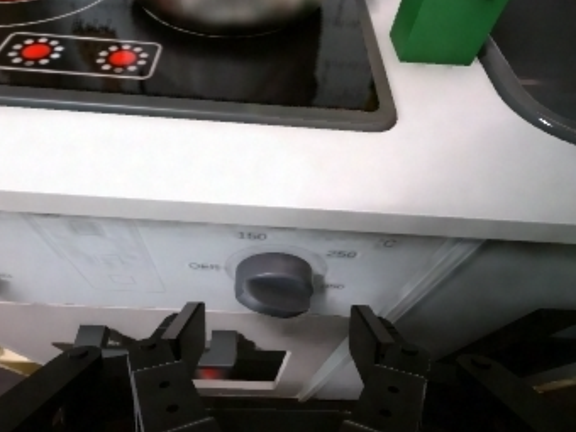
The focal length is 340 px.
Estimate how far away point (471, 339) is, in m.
0.268
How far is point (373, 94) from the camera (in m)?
0.148
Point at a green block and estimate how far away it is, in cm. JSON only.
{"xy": [449, 7], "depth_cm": 15.0}
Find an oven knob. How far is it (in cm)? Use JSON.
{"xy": [273, 287], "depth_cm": 16.2}
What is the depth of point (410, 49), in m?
0.165
